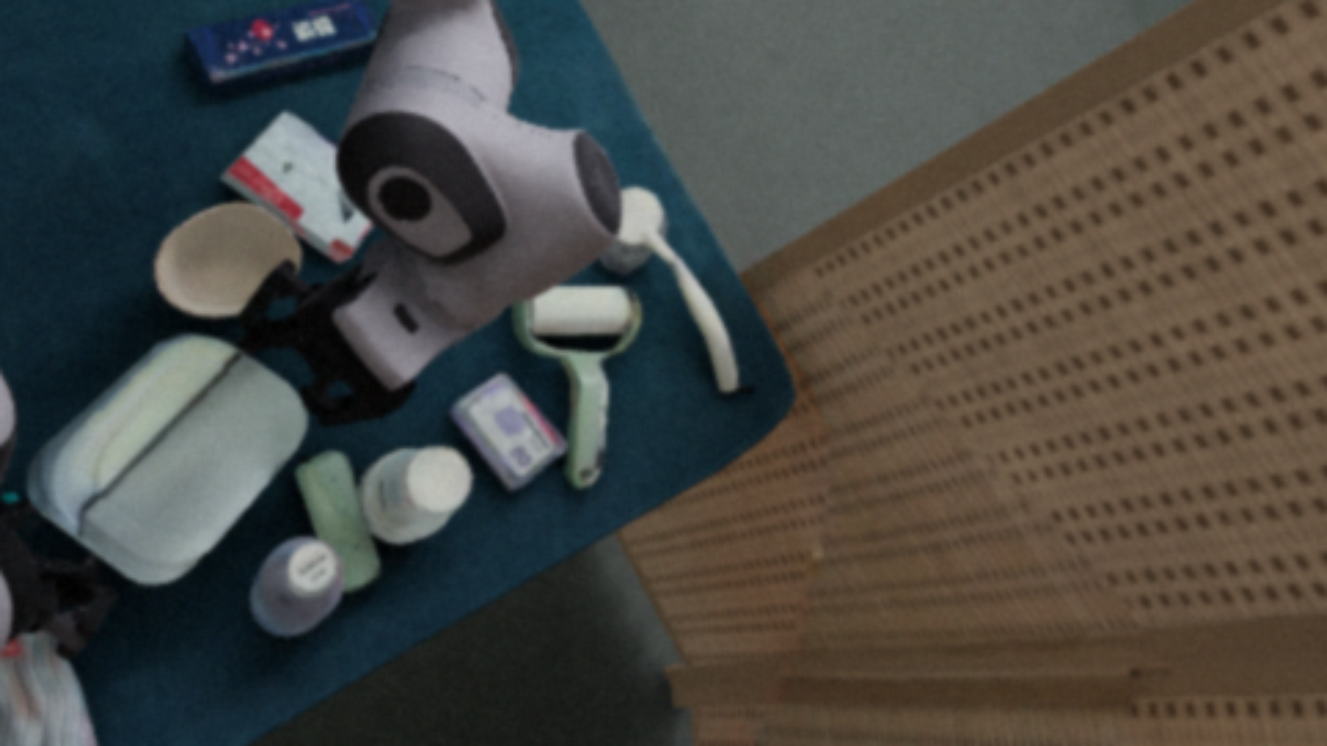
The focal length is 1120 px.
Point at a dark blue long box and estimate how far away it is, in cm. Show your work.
Pixel: (295, 26)
Opposite edges: (193, 64), (377, 18)
Apparent size = √((377 − 193)² + (64 − 18)²) = 190 px
Actual size ≈ 17.6 cm
Distance from the camera = focal length × actual size / apparent size = 1120 × 17.6 / 190 = 103.7 cm
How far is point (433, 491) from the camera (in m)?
0.839
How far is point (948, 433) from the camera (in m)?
1.066
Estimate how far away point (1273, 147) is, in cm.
71.6
